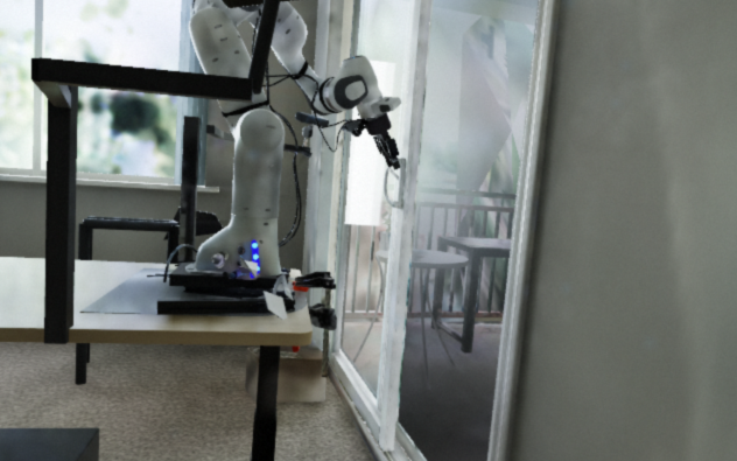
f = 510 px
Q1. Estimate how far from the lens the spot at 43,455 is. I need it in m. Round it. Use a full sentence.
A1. The spot at 43,455 appears at a camera distance of 1.4 m.

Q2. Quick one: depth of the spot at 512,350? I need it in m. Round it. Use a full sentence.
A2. The spot at 512,350 appears at a camera distance of 1.0 m.

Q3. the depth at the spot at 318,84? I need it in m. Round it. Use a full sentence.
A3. The estimated depth of the spot at 318,84 from the camera is 1.5 m.

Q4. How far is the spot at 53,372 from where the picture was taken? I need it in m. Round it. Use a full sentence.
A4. The range from the camera to the spot at 53,372 is 2.4 m.

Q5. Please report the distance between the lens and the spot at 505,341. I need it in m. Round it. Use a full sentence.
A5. Along the camera's viewing axis, the spot at 505,341 is 1.0 m out.

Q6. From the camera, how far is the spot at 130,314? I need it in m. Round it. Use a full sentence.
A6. The spot at 130,314 has a depth from the camera of 1.0 m.

